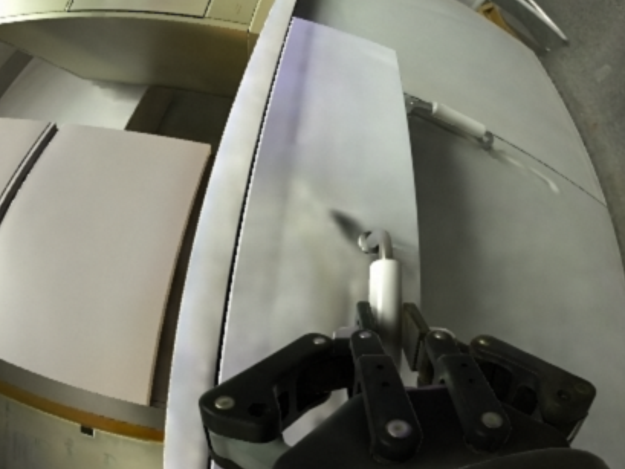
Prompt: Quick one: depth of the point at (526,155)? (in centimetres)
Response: 42.7 centimeters.

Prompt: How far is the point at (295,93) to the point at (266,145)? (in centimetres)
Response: 6.1 centimeters.

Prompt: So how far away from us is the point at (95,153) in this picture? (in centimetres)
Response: 39.4 centimeters.

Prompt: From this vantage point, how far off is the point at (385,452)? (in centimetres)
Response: 5.9 centimeters.

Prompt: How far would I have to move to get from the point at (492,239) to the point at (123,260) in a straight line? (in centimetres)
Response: 43.0 centimeters.

